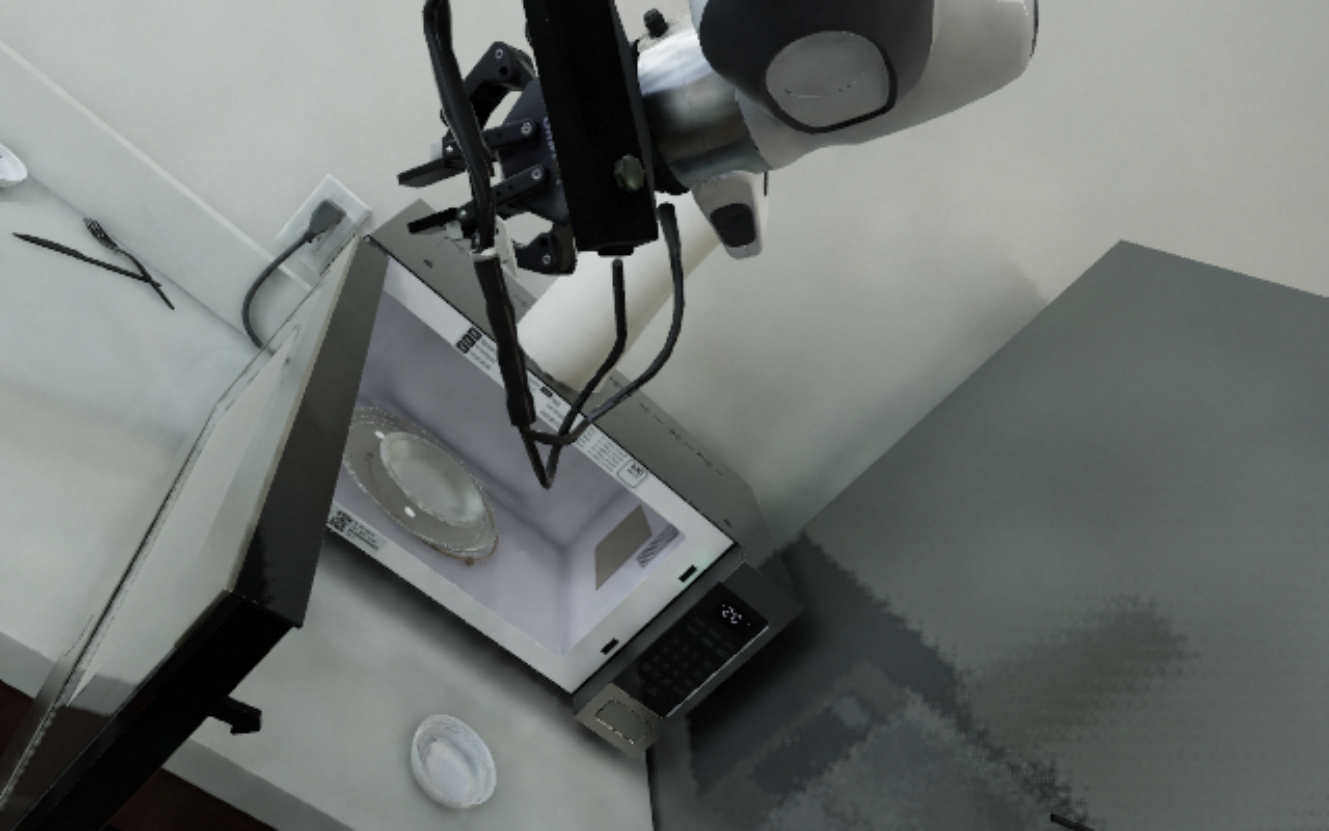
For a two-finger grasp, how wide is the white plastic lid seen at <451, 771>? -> ~9.3 centimetres
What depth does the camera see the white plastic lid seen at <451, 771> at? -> ~78.7 centimetres
